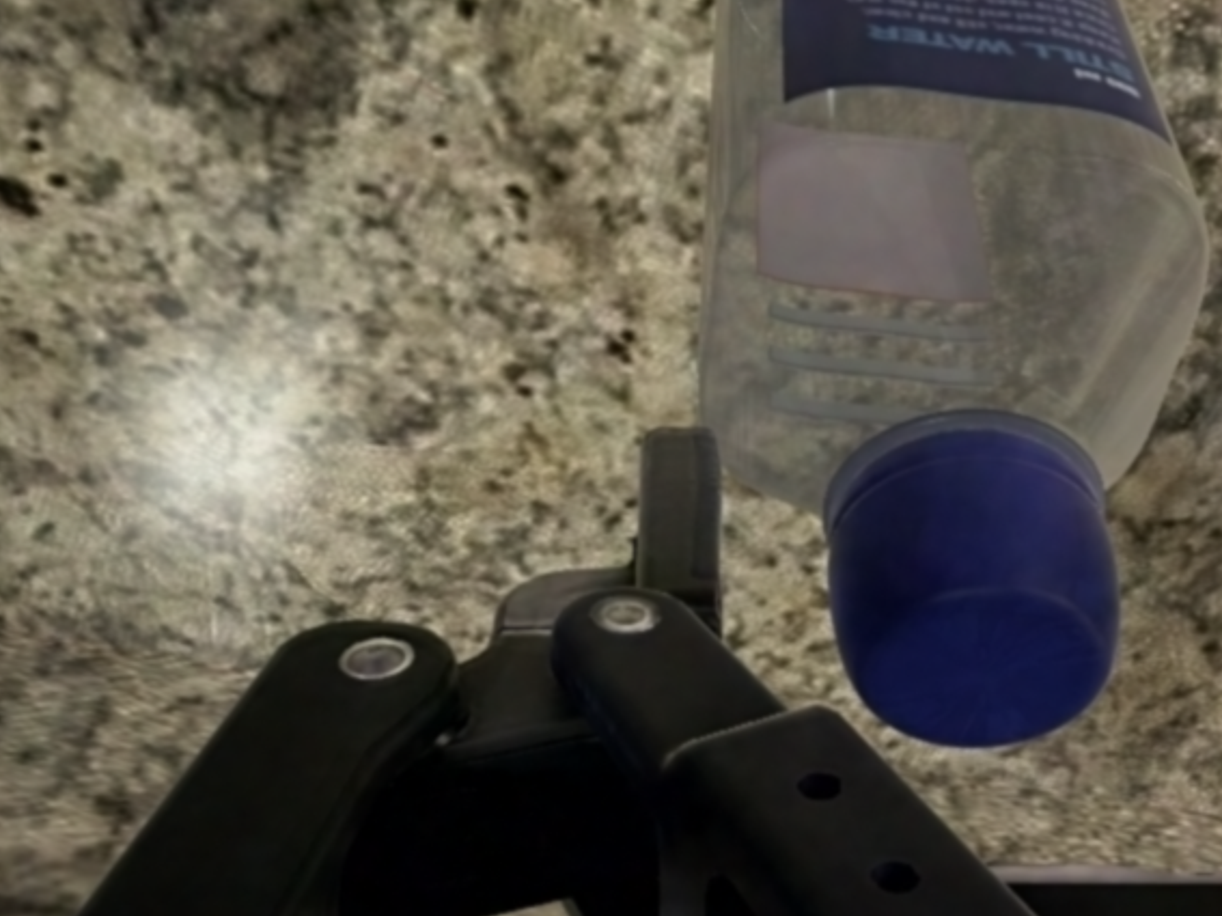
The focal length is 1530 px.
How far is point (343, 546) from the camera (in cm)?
41.5
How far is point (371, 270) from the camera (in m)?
0.354
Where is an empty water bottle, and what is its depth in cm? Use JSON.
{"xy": [858, 257], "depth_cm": 17.5}
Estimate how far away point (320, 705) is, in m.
0.108
